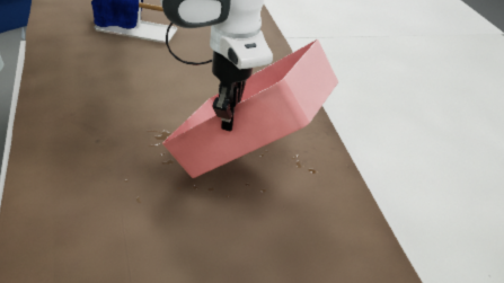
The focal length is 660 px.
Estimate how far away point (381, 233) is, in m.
1.355
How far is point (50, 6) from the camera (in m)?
2.165
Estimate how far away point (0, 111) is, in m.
2.935
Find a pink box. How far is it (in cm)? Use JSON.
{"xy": [292, 88], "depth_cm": 120.6}
